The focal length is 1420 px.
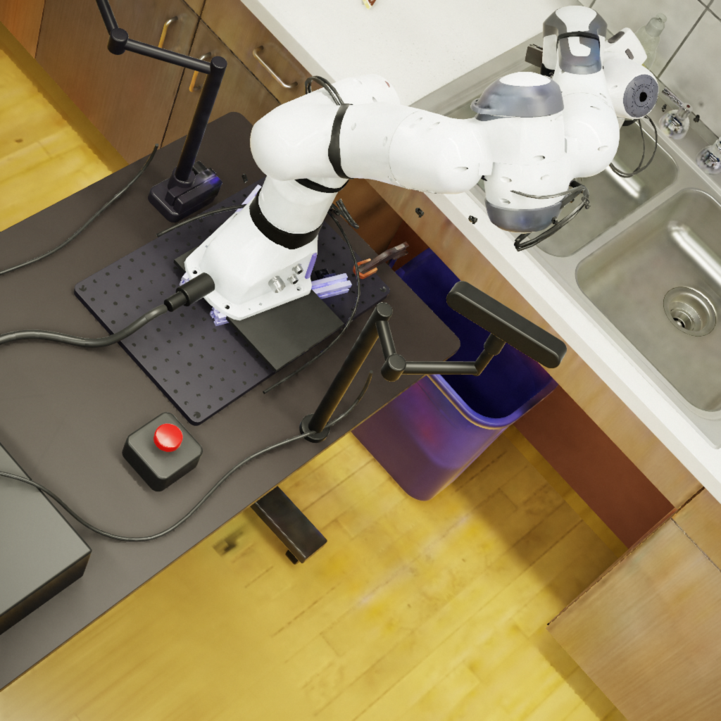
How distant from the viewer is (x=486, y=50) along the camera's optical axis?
275.5 centimetres

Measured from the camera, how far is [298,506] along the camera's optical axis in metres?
3.096

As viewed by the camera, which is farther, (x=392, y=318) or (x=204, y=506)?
(x=392, y=318)

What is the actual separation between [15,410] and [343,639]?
3.610ft

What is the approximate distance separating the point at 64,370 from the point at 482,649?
1.286 meters

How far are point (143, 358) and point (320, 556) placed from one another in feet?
3.174

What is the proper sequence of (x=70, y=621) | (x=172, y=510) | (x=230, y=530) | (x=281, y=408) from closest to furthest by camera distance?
(x=70, y=621), (x=172, y=510), (x=281, y=408), (x=230, y=530)

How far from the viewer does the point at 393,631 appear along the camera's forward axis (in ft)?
9.877

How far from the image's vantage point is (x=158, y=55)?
83.89 inches

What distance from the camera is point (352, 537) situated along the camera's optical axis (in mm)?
3097

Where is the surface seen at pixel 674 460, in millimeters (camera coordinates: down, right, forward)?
(175, 550, 2478)

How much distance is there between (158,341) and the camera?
2.241m

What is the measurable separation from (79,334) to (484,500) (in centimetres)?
131.4

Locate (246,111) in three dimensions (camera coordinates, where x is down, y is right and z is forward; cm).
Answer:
(-50.5, -23.1, 287.7)

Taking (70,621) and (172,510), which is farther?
(172,510)

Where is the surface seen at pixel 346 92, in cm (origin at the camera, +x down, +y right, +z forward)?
(-39.1, -2.1, 207.1)

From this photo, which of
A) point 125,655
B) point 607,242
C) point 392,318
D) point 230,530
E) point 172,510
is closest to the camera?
point 172,510

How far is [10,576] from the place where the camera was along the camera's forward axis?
1.887 metres

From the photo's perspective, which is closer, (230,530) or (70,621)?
(70,621)

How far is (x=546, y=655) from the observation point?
309.5 centimetres

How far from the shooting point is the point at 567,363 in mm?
2555

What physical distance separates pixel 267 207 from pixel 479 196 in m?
0.491

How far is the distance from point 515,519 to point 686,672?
2.071ft
